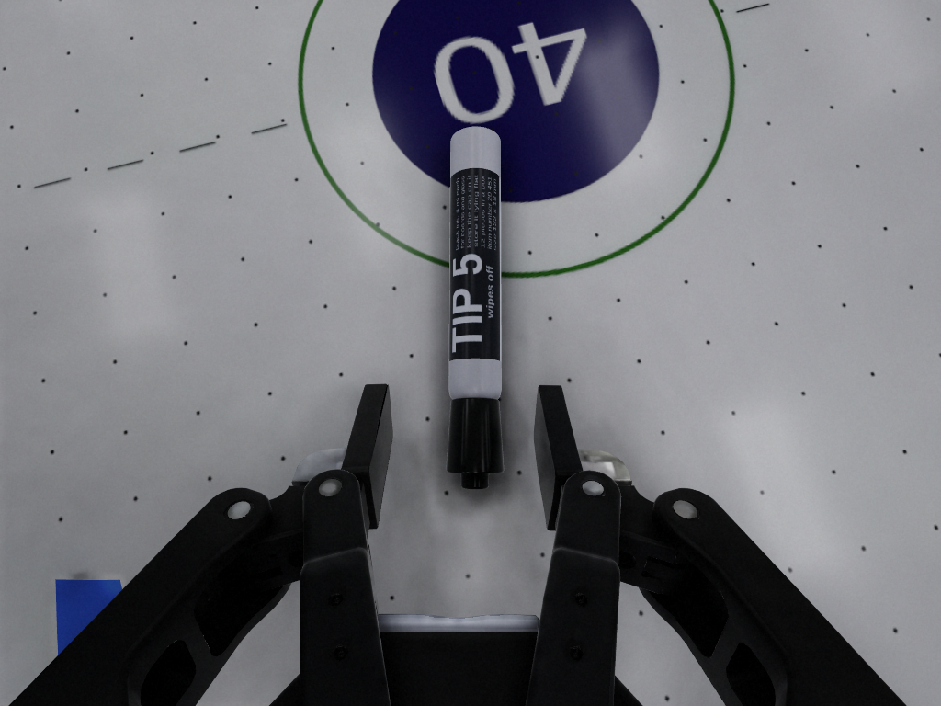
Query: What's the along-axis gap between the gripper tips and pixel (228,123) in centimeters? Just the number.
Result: 8.5
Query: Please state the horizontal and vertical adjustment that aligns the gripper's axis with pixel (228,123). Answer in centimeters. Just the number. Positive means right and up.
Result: -9.1, +7.1
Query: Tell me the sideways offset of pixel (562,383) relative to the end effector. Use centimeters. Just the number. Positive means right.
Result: +3.4
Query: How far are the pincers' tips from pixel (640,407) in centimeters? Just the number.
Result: 6.2
